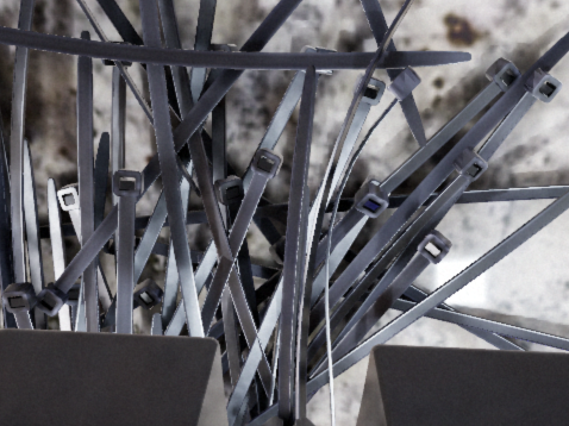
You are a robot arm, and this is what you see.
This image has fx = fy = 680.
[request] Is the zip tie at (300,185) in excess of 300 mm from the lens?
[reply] no
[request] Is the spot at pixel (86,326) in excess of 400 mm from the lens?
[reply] no
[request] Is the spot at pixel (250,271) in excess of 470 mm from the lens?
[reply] no
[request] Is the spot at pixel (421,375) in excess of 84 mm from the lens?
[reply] no
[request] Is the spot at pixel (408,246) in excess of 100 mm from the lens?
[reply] yes
